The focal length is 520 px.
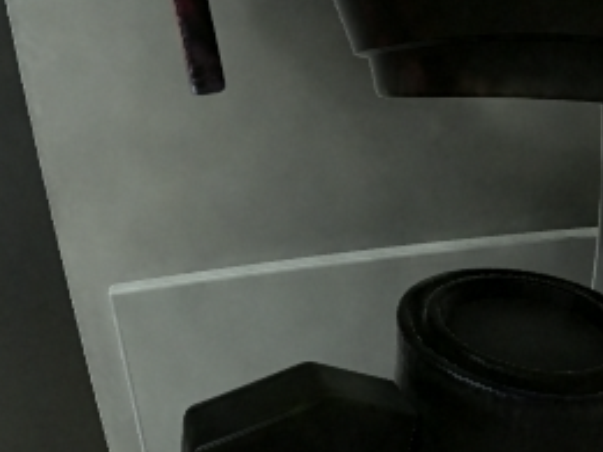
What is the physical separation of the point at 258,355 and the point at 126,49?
0.20 metres

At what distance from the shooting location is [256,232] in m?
0.32

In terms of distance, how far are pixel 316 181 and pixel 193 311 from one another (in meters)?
0.11

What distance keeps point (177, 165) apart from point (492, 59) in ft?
0.72

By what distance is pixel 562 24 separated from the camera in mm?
101

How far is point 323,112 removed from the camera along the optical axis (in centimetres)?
31.4

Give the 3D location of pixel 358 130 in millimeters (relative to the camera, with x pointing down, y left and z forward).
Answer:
(-58, -37, 321)

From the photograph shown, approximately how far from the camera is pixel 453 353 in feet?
0.48

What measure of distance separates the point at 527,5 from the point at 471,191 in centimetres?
25.6

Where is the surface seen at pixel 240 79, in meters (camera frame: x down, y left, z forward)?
(-0.085, 0.032, 0.298)

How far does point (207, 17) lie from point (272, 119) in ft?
0.62

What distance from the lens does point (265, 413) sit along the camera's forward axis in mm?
136

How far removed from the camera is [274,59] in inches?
11.81

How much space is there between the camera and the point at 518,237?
0.36 m

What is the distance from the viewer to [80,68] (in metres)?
0.27

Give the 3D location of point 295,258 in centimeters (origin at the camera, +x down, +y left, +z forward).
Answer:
(2.0, 0.4, 33.0)

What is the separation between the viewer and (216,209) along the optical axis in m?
0.31
